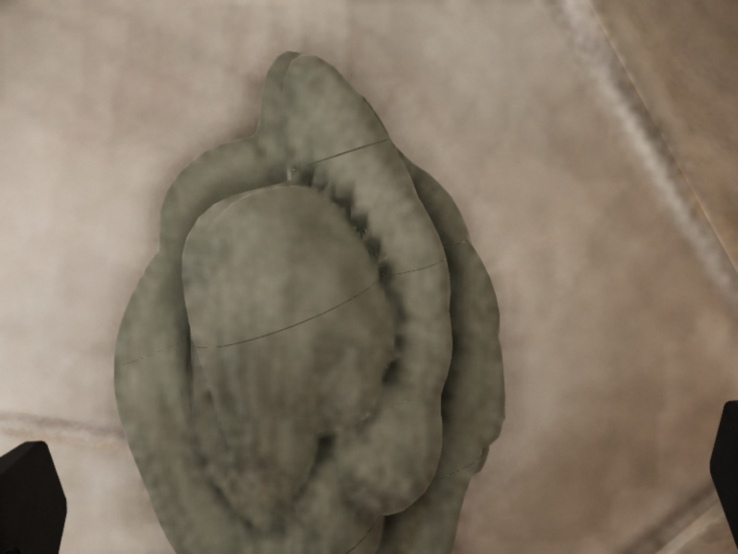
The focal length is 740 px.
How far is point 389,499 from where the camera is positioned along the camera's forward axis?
0.446ft

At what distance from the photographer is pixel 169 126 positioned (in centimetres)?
17.4

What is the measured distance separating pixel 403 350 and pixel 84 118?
0.307 feet

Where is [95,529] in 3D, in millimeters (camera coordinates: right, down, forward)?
(-67, 61, 179)

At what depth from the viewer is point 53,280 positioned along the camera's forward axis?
17.3 cm

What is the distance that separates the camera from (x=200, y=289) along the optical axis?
4.75 inches

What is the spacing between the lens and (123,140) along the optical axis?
0.173m

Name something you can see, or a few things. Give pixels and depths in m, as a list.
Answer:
- grey green cloth (268, 307): 0.118 m

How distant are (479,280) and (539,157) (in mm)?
58

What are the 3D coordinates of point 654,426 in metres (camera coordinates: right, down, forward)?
(0.081, 0.042, 0.207)

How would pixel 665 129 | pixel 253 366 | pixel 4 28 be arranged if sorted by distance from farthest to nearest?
pixel 665 129 → pixel 4 28 → pixel 253 366

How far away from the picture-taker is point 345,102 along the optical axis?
0.452 feet

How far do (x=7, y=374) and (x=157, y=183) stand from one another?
0.187 ft

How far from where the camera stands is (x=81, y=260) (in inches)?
6.82

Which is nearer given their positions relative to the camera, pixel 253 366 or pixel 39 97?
pixel 253 366

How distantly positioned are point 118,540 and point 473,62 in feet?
0.487

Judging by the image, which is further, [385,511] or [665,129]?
[665,129]

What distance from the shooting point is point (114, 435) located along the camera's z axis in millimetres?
178
